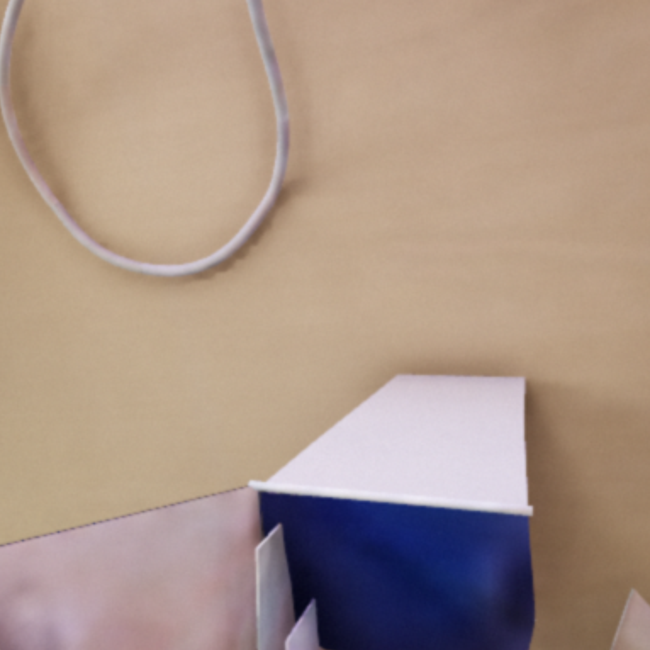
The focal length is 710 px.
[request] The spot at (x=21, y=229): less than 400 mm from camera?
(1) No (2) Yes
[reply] 2
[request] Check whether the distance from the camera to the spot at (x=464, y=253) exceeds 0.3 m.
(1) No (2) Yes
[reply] 1
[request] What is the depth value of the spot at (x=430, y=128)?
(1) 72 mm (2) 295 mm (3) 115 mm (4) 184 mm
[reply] 4
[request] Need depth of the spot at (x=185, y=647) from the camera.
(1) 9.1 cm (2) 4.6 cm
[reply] 1
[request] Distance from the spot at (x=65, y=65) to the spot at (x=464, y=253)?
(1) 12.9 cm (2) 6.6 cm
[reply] 1
